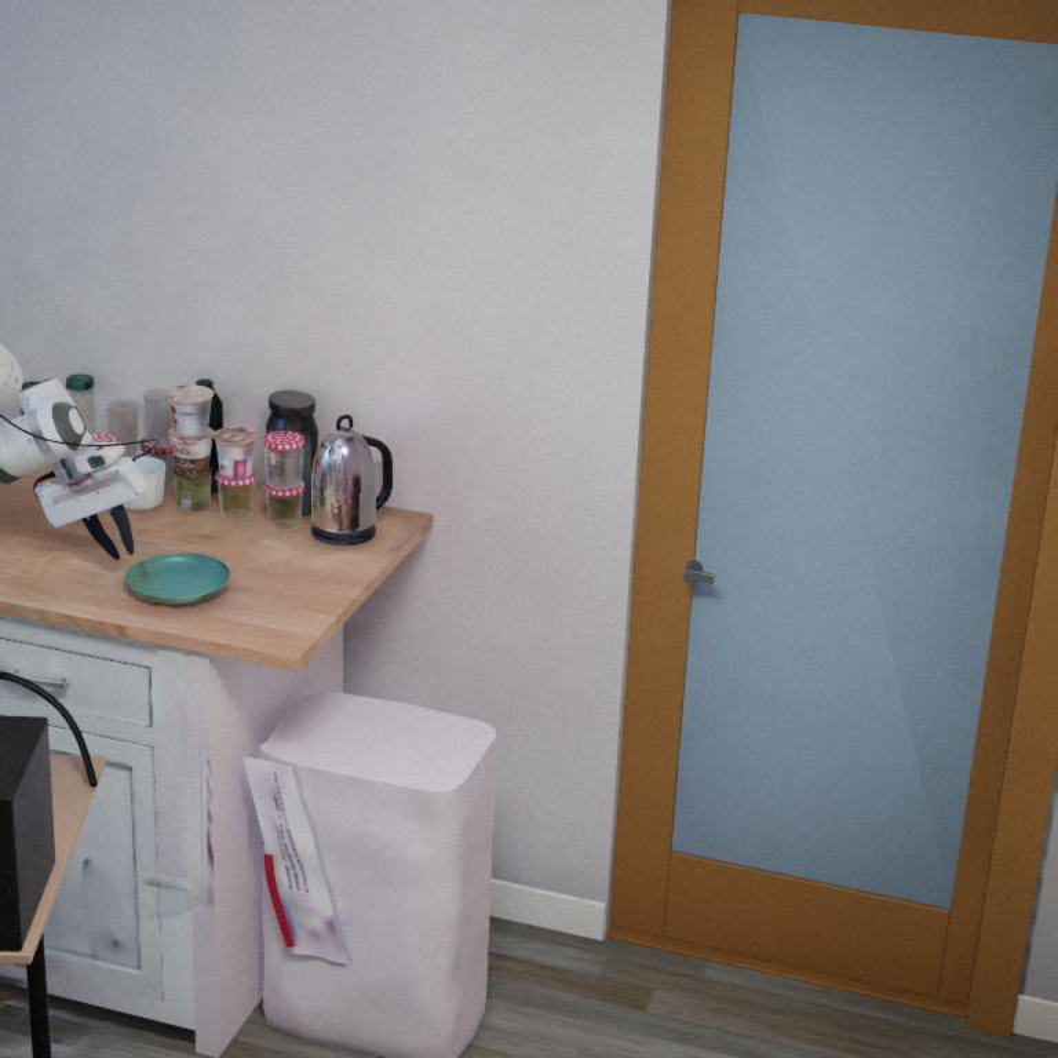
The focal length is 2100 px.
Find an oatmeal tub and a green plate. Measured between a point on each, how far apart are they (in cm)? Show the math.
Oatmeal tub: at (241, 451), depth ≈ 403.2 cm
Green plate: at (156, 571), depth ≈ 386.4 cm
Difference in the image plane ≈ 26.4 cm
Depth difference = 403.2 - 386.4 = 16.8 cm
Distance = √(difference in the image plane² + depth difference²) = √(26.4² + 16.8²) = 31.3 cm
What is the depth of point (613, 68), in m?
3.71
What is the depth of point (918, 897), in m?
4.21
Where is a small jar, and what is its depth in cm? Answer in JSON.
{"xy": [237, 502], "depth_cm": 407.7}
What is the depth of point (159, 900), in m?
3.92
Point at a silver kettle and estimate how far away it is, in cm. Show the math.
Pixel: (342, 453)
Opposite edges: (351, 417), (351, 545)
Size in pixels = 545 - 417 = 128 px
Real size ≈ 24.4 cm
Distance = focal length × real size / size in pixels = 2100 × 24.4 / 128 = 400.3 cm
